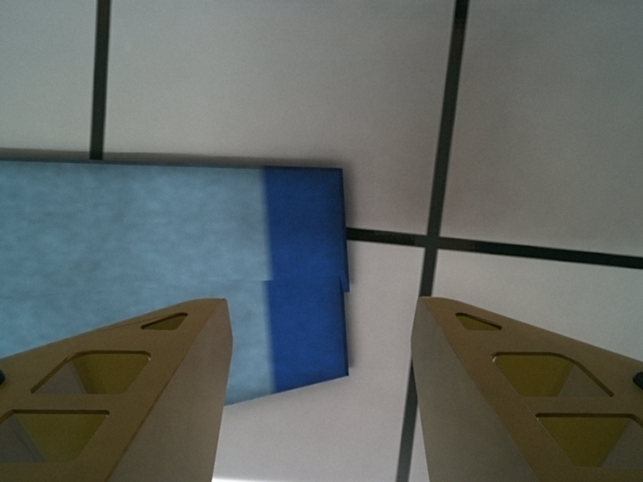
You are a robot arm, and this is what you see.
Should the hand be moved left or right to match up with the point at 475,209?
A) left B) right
B) right
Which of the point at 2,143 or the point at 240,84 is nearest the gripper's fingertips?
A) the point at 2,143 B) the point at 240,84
B) the point at 240,84
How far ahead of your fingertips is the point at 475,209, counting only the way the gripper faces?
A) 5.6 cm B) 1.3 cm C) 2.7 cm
A) 5.6 cm
